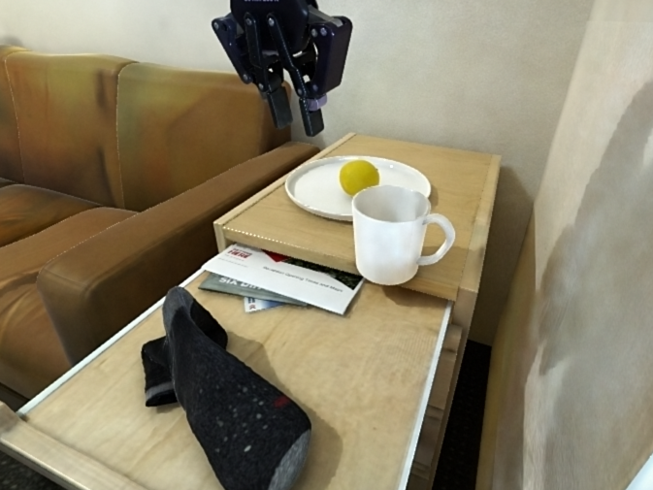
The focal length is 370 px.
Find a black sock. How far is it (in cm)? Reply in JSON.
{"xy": [261, 432], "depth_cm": 29.8}
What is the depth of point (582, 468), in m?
0.282
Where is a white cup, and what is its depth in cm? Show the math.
Position in the image: (389, 259)
Edge pixels: (354, 237), (453, 230)
Span in pixels = √((453 - 354)² + (237 - 230)²) = 99 px
True span ≈ 11.8 cm
Distance = focal length · true span / span in pixels = 370 · 11.8 / 99 = 44.1 cm
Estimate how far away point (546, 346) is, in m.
0.478
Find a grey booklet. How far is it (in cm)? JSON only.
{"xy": [225, 286], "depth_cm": 49.8}
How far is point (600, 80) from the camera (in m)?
0.520
